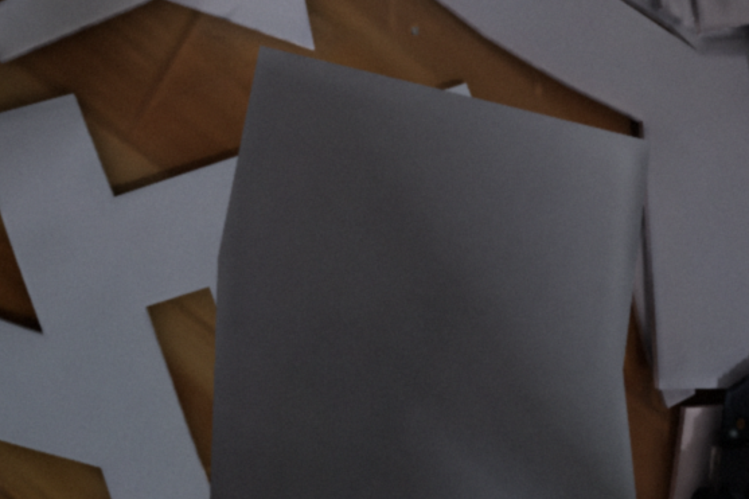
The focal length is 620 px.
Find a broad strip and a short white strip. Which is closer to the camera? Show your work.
Broad strip: at (409, 322), depth ≈ 8.0 cm
Short white strip: at (75, 7), depth ≈ 23.1 cm
Compare the depths: 8.0 < 23.1
Closer to the camera: broad strip
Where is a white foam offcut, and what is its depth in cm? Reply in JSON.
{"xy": [675, 93], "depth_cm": 27.5}
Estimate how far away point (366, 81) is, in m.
0.078
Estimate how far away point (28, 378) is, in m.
0.213
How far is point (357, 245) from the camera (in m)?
0.079
